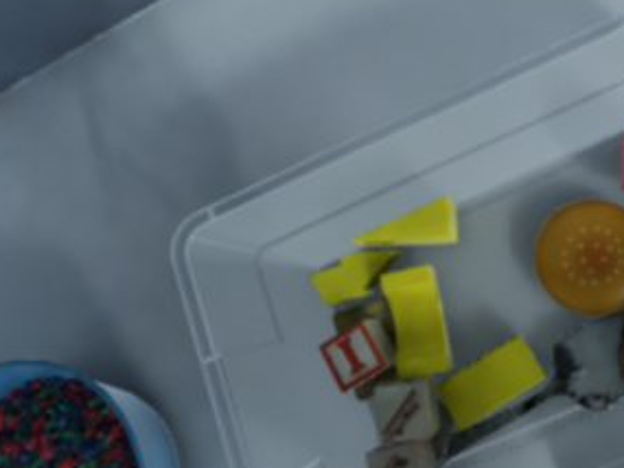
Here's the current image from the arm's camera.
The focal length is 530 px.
direct distance the toy bun at pixel (592, 267)–the wooden toy block at pixel (401, 420) (cm) = 13.8
estimated depth of the toy bun at pixel (592, 267) (cm) = 28.1
further back: the surface at (246, 57) or the wooden toy block at pixel (401, 420) = surface at (246, 57)
the surface at (49, 97) z-depth (cm) = 49.2
sensor-to-surface at (73, 429) distance (cm) = 37.8
lens-to-surface at (537, 241) distance (cm) = 30.3
